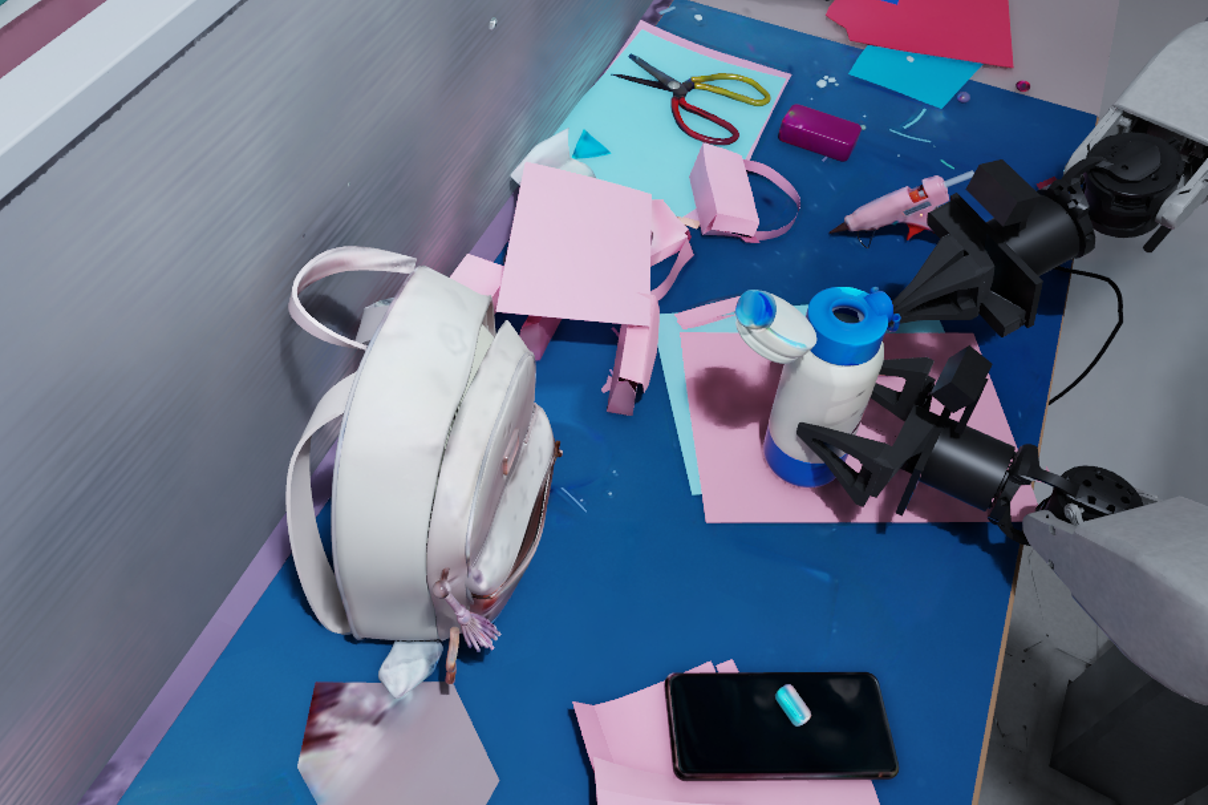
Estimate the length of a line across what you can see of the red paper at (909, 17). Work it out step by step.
Physical span ≈ 24.5 cm
Endpoints: (828, 9), (1010, 28)
Span in pixels = √((1010 − 828)² + (28 − 9)²) = 183 px
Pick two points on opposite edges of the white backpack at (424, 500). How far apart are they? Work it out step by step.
Physical span ≈ 28.4 cm
Endpoints: (423, 640), (426, 267)
Span in pixels = √((426 − 423)² + (640 − 267)²) = 373 px
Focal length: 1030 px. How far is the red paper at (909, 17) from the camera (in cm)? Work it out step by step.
Distance = focal length × physical span / span in pixels = 1030 × 24.5 / 183 = 137.9 cm
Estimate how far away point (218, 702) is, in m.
0.79
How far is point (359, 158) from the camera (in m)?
0.79
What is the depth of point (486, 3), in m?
0.91
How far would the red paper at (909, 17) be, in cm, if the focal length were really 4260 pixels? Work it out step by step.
Distance = focal length × physical span / span in pixels = 4260 × 24.5 / 183 = 570.3 cm
